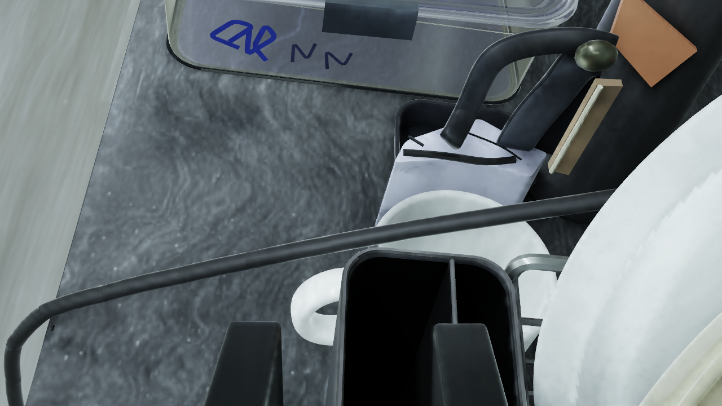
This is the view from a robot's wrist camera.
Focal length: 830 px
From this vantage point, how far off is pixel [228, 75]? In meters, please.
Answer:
about 0.539 meters
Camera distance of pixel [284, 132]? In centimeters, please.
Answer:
about 51.7 centimeters
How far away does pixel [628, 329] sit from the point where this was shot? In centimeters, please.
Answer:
about 23.0 centimeters
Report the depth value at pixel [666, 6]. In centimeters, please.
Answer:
about 39.1 centimeters
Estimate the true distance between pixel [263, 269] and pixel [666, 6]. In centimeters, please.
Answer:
about 24.3 centimeters
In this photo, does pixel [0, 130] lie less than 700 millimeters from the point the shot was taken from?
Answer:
no
